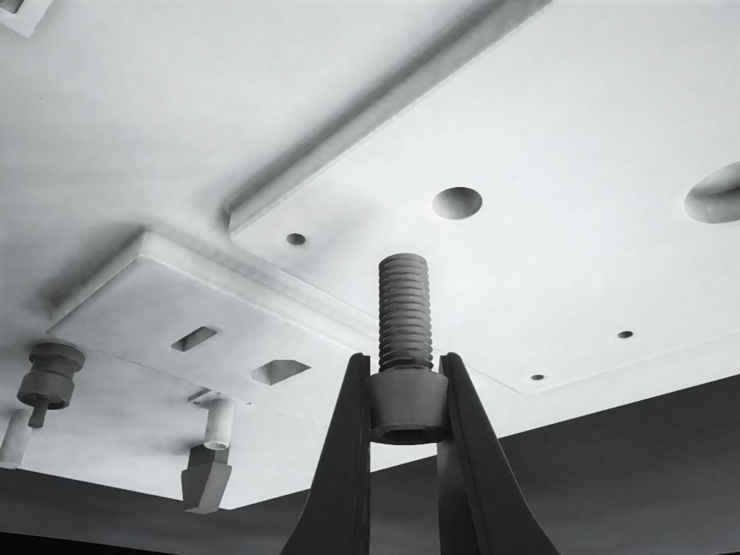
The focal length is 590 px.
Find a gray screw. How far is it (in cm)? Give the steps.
Pixel: (403, 294)
Endpoints: (406, 252), (406, 444)
Apparent size = 444 − 252 = 192 px
Actual size ≈ 2.9 cm
Depth = focal length × actual size / apparent size = 590 × 2.9 / 192 = 8.9 cm
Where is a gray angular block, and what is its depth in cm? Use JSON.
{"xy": [212, 472], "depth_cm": 23.2}
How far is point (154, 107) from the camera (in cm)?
9.9
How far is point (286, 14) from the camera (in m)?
0.09
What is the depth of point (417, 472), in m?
0.30
